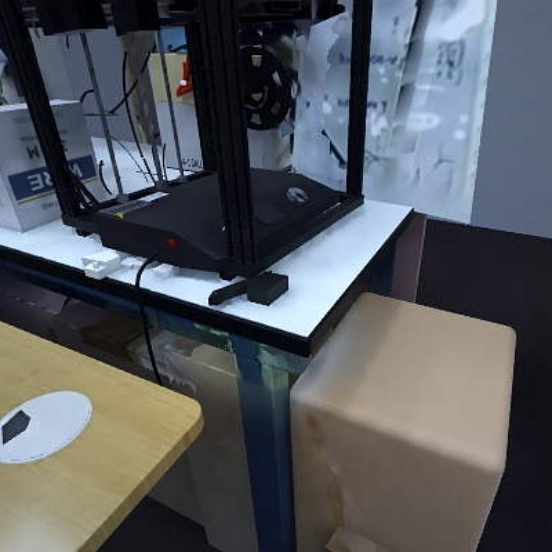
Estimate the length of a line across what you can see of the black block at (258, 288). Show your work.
Physical span ≈ 9.2 cm
Edge pixels: (222, 288), (288, 288)
Apparent span = 288 - 222 = 66 px
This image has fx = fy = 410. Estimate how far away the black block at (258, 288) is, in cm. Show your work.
Depth = focal length * physical span / apparent span = 410 * 9.2 / 66 = 57.2 cm
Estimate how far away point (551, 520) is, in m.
1.121
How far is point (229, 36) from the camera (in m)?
0.443
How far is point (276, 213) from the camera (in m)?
0.717
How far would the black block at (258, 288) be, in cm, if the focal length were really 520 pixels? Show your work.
Depth = focal length * physical span / apparent span = 520 * 9.2 / 66 = 72.5 cm
